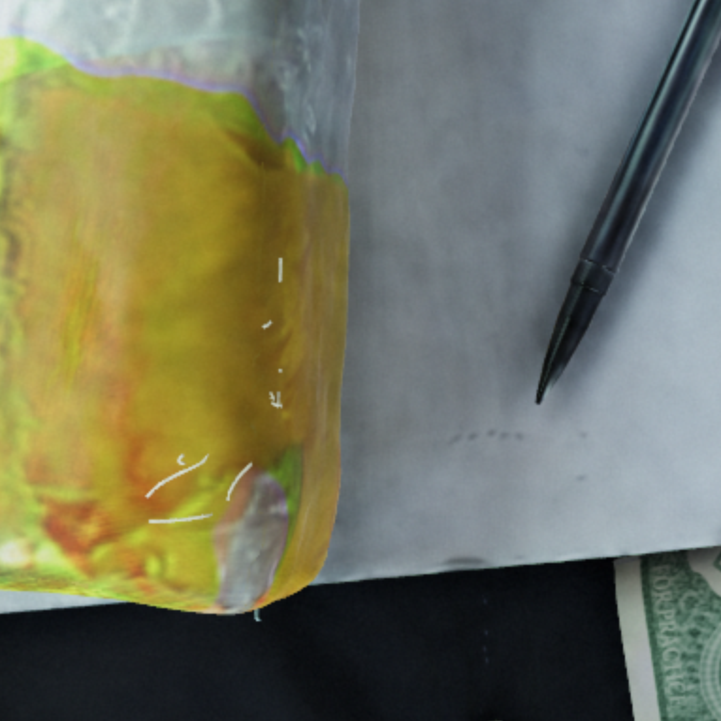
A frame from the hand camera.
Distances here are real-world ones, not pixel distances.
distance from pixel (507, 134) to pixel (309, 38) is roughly 2.5 inches
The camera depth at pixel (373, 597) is 12.1 inches.
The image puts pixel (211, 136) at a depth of 9.3 inches.
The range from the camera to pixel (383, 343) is 11.8 inches.
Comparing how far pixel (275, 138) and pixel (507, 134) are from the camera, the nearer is pixel (275, 138).
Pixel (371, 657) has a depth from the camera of 12.2 inches.
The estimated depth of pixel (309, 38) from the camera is 9.7 inches.
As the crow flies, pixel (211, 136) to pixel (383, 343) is 3.0 inches.
